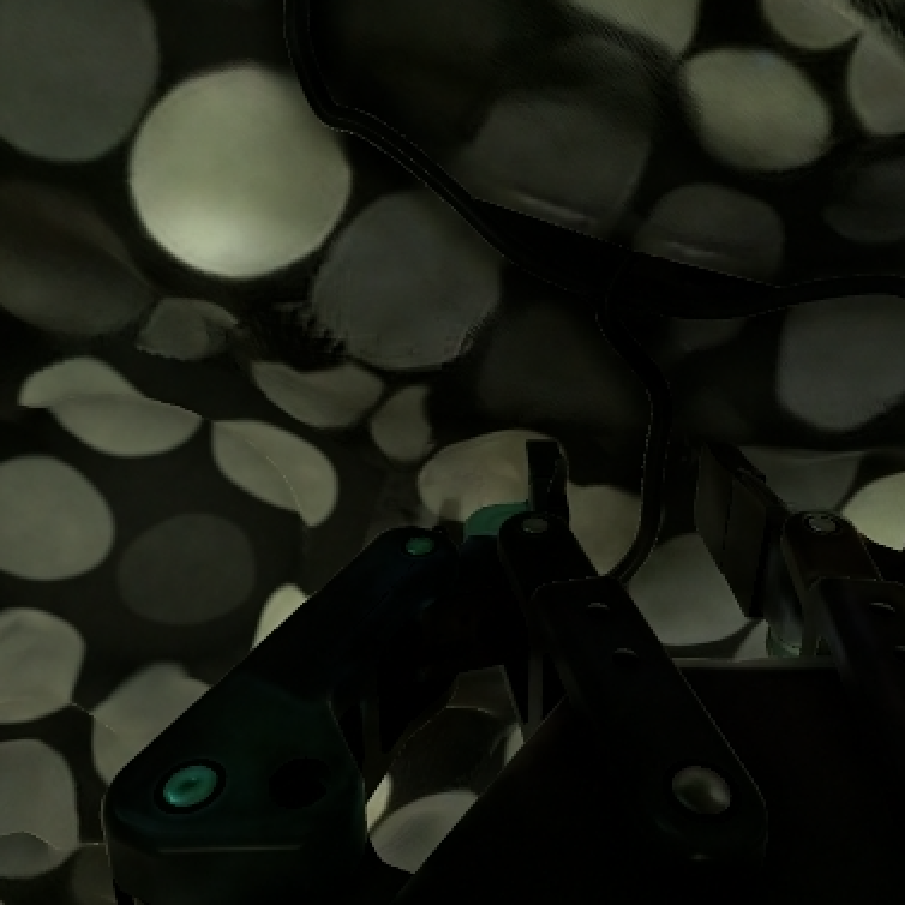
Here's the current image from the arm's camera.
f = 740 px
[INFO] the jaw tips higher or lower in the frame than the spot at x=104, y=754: Higher
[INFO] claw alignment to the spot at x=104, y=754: Left by 157 millimetres; down by 117 millimetres
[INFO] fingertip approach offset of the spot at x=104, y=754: 47 millimetres
